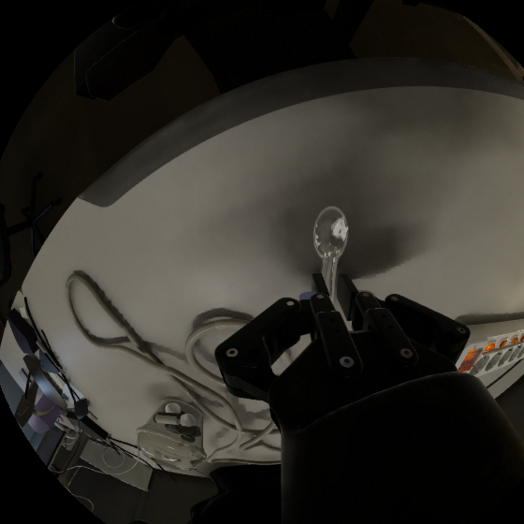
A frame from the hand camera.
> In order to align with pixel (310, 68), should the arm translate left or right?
Left!
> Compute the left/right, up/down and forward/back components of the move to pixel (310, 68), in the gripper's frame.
1.6 centimetres to the left, then 17.6 centimetres up, then 0.7 centimetres forward.
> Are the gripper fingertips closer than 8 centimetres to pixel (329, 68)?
No.
